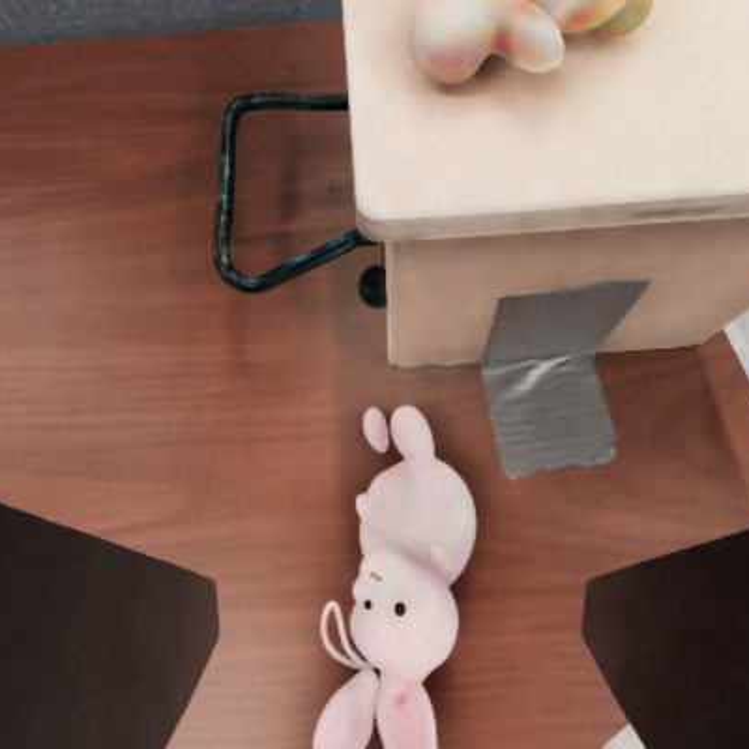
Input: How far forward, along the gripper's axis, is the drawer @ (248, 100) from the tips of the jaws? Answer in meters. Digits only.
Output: 0.156
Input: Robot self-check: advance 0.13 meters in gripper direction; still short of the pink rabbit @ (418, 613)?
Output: No.
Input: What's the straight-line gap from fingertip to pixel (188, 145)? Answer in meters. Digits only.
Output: 0.261
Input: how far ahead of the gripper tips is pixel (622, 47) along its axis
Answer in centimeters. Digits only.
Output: 6.7
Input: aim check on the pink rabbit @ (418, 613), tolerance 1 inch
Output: No.
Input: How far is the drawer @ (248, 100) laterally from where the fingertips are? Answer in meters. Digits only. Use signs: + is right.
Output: -0.064
